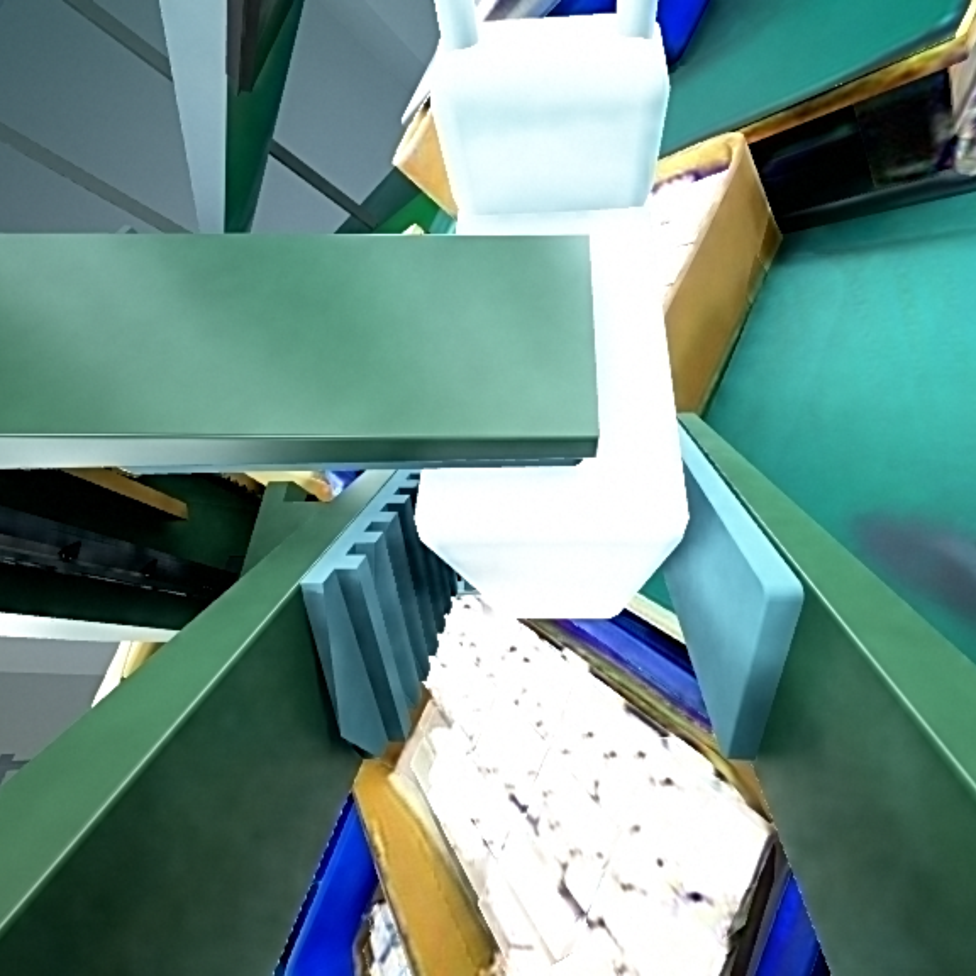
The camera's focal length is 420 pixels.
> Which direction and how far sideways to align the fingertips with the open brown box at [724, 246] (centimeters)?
Close to 9.5 centimeters right.
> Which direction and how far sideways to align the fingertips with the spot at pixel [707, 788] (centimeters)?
Close to 8.1 centimeters right.
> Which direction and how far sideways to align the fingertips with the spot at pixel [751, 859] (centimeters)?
Close to 9.4 centimeters right.
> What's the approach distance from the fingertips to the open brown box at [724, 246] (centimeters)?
22.6 centimeters forward.
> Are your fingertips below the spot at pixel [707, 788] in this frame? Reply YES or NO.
NO.
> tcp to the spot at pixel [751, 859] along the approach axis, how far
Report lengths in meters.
About 0.034 meters.
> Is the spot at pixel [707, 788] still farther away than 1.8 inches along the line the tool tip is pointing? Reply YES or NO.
YES.
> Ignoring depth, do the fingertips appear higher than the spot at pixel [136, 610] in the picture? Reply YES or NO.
YES.
